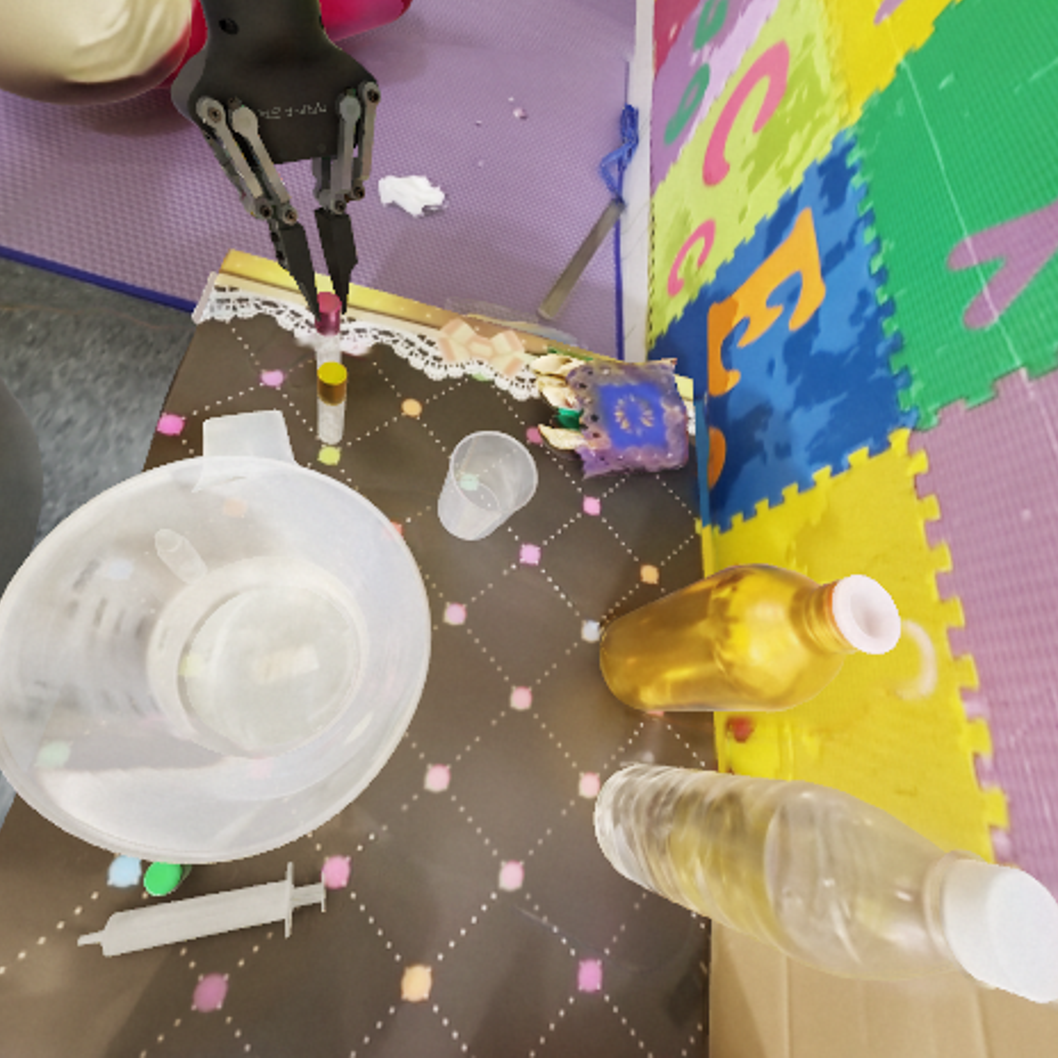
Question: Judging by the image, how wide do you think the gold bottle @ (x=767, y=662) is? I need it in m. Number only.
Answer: 0.075

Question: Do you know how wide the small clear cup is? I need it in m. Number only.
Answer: 0.078

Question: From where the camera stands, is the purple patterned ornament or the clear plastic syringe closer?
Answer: clear plastic syringe

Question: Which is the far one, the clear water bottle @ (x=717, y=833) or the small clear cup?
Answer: small clear cup

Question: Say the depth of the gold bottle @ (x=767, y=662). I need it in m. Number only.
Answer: 0.253

